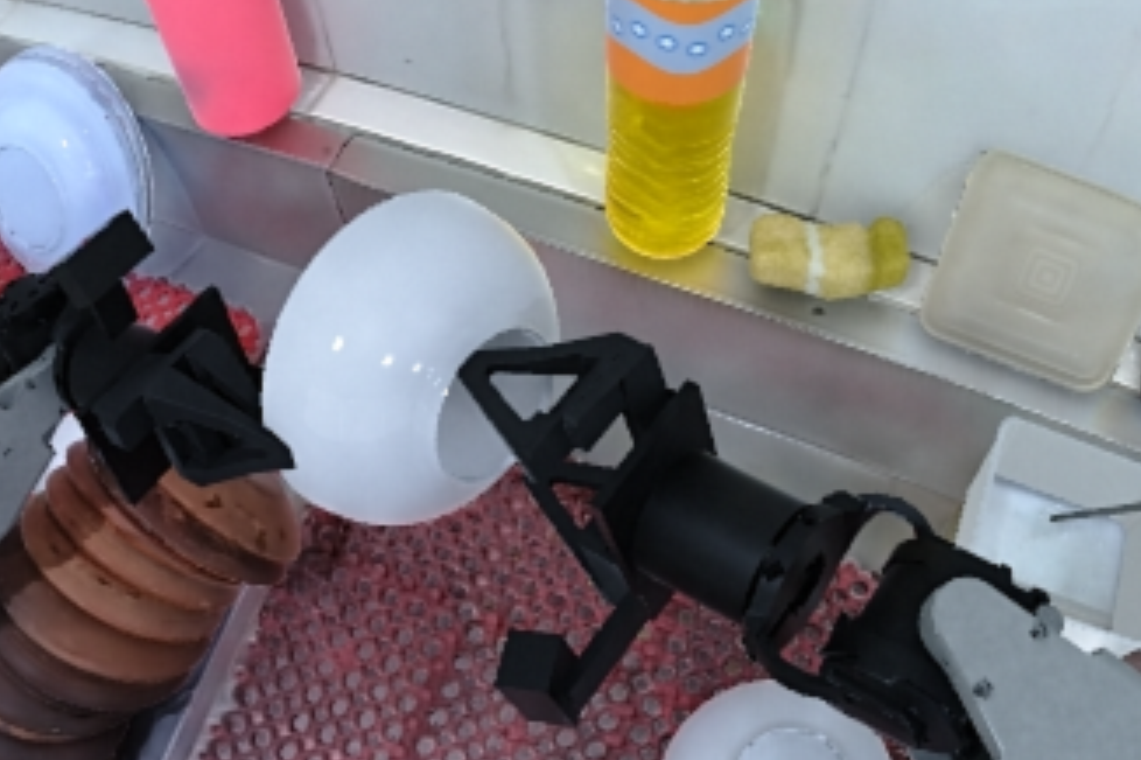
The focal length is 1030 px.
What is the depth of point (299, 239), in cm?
83.6
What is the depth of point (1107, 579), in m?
0.722
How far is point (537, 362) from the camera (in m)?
0.419
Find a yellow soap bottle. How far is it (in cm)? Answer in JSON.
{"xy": [677, 1], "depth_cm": 49.2}
